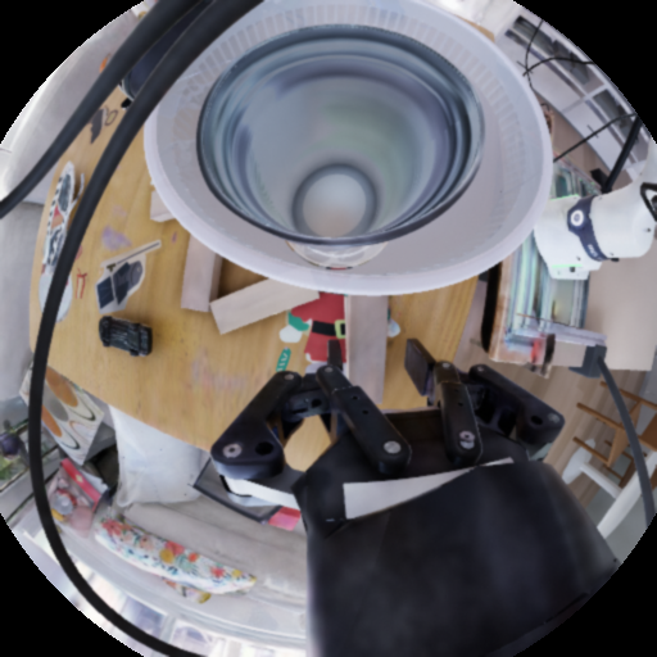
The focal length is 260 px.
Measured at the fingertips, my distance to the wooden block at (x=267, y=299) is 7.8 cm.
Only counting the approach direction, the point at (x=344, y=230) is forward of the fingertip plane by 3.6 cm.
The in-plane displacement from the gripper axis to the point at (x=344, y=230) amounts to 1.7 cm to the left and 7.7 cm up.
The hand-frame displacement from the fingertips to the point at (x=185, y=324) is 14.4 cm to the left, 1.0 cm up and 2.7 cm forward.
